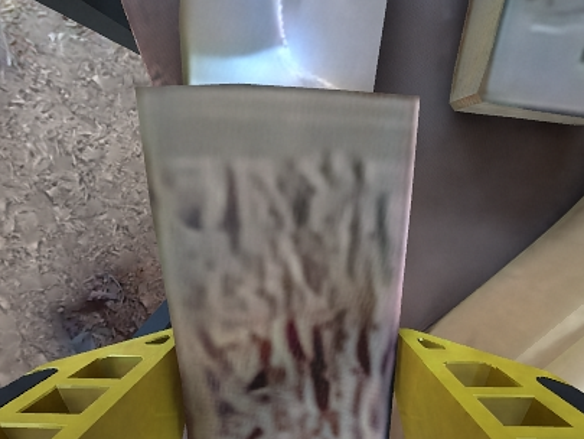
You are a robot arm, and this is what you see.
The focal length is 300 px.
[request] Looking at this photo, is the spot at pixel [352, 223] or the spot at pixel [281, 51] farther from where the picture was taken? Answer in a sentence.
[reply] The spot at pixel [281, 51] is the farther one.
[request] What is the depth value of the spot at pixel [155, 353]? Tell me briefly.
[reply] Roughly 7.2 cm.
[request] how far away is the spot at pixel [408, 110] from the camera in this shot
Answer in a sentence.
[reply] The depth is 6.4 cm.
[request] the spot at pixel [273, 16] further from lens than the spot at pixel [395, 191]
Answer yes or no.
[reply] Yes.
